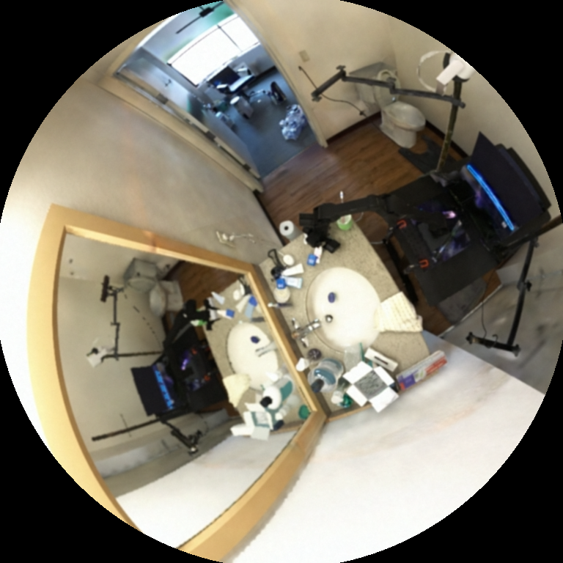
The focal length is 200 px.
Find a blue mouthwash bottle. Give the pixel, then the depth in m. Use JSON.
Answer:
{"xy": [330, 366], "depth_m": 0.757}

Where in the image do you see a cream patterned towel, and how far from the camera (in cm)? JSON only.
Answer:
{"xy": [405, 317], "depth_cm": 72.7}

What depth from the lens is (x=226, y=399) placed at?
44.7 cm

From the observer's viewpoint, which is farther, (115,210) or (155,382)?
(115,210)

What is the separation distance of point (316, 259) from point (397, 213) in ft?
1.501

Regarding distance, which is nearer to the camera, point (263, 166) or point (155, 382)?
point (155, 382)

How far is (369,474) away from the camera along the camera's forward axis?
29.9 centimetres

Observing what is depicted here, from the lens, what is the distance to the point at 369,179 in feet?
5.490

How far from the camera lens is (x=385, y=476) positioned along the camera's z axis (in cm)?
26.3

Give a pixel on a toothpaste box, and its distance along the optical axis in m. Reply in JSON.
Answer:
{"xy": [406, 379], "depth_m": 0.624}

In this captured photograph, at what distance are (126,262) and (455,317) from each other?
2.081 m

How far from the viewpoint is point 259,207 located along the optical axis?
2.028m

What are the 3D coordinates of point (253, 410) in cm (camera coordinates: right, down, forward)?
(-8.3, 38.1, 49.3)

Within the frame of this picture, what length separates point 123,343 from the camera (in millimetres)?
303

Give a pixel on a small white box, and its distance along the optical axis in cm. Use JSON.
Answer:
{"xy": [381, 360], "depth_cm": 72.9}

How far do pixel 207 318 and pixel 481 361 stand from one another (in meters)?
0.978

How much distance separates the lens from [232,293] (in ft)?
2.490

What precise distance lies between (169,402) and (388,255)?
1.773 metres

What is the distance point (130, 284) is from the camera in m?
0.388

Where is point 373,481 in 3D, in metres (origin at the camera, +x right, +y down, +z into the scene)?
(0.224, 0.488, 0.264)

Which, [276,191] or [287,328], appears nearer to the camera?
[287,328]
